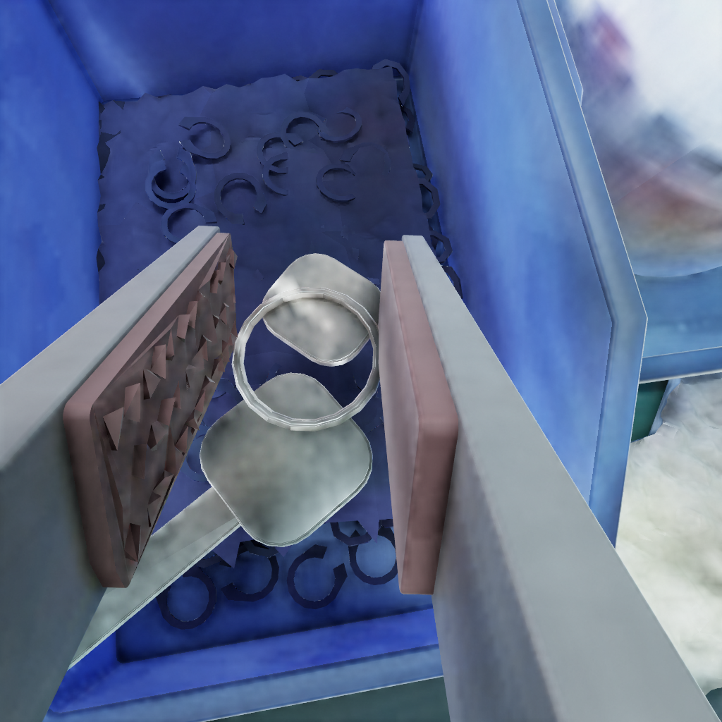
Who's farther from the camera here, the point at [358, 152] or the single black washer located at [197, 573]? The point at [358, 152].
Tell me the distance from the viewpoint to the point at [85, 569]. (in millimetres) 46 mm.
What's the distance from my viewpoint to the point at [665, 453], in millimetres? 166 mm.
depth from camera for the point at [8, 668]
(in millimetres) 35 mm.
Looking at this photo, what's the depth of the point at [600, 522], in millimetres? 112 mm.
